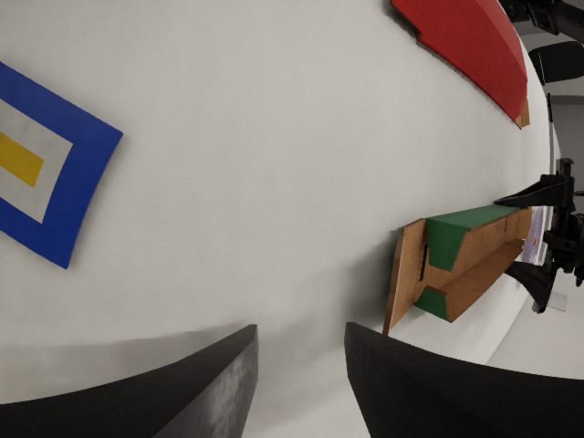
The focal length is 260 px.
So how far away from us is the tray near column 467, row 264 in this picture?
In camera coordinates, the tray near column 467, row 264 has a depth of 18.6 centimetres.
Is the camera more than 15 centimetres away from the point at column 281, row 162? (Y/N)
N
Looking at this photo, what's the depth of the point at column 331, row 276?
The point at column 331, row 276 is at a depth of 11.1 centimetres.
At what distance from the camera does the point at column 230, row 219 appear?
The point at column 230, row 219 is at a depth of 8.4 centimetres.
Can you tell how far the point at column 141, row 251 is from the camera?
The point at column 141, row 251 is at a depth of 7.1 centimetres.
